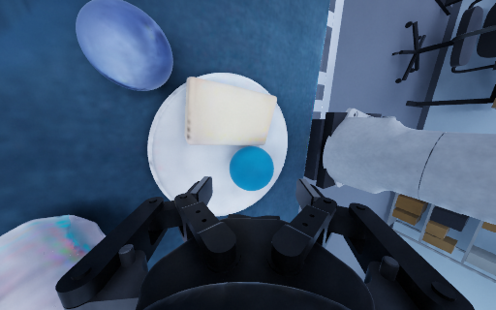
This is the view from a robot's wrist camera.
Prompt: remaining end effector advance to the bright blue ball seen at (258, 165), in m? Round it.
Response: 0.03 m.

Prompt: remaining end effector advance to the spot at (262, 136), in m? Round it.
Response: 0.06 m.

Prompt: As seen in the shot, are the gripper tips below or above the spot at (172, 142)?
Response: Below.

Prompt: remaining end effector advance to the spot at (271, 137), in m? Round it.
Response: 0.11 m.

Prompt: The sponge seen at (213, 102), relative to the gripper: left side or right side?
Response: Left.

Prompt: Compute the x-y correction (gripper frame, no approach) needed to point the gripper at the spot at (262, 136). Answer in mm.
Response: Right: 10 mm and up: 43 mm.

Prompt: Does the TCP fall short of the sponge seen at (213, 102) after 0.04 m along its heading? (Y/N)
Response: N.

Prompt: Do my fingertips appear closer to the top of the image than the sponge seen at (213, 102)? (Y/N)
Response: N.

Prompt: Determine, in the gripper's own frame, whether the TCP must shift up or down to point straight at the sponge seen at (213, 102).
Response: Up.

